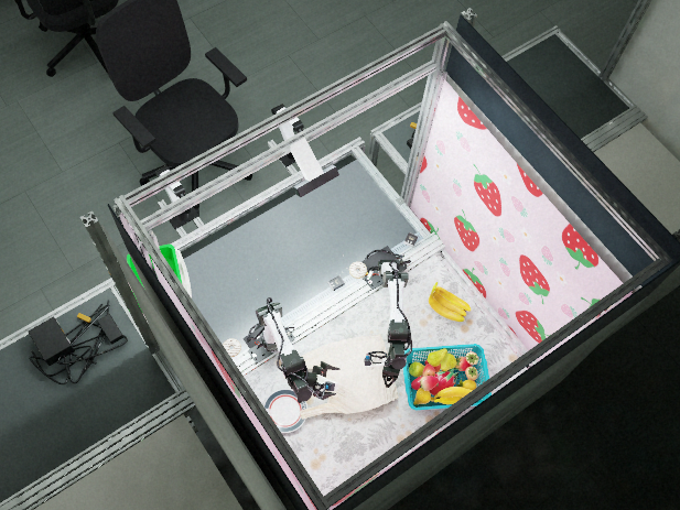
At what distance from the camera does the red fake dragon fruit at [445, 379] appear (m)?
=> 3.33
At what distance from the camera does the spot at pixel [217, 377] appear (m)?
=> 2.19
At what distance from the camera does the spot at pixel [628, 481] appear (m)?
=> 4.02
At what distance from the camera does the spot at pixel [29, 441] appear (m)?
=> 3.23
At what distance from the camera does the spot at pixel [624, 269] appear (m)?
=> 2.66
At what distance from the camera does the spot at pixel [256, 137] appear (m)?
=> 2.54
